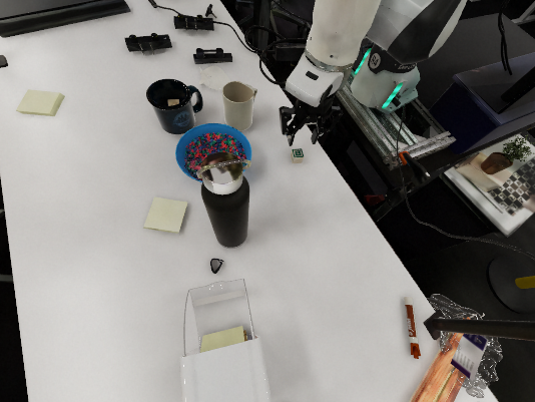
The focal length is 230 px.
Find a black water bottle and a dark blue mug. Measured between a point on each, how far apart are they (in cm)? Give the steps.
Black water bottle: pixel (233, 222), depth ≈ 38.1 cm
Dark blue mug: pixel (174, 121), depth ≈ 59.2 cm
Offset across the image ≈ 31.4 cm
Depth offset = 59.2 − 38.1 = 21.1 cm
Distance = √(offset across the image² + depth offset²) = √(31.4² + 21.1²) = 37.8 cm
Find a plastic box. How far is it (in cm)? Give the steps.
Position in the image: (227, 391)
Edges: (180, 378), (265, 364)
Size in pixels = √((265 − 180)² + (378 − 364)²) = 86 px
True size ≈ 11.5 cm
Depth = focal length × true size / size in pixels = 230 × 11.5 / 86 = 30.8 cm
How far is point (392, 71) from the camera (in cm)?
60.2
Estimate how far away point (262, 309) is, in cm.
48.7
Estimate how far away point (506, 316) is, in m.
1.362
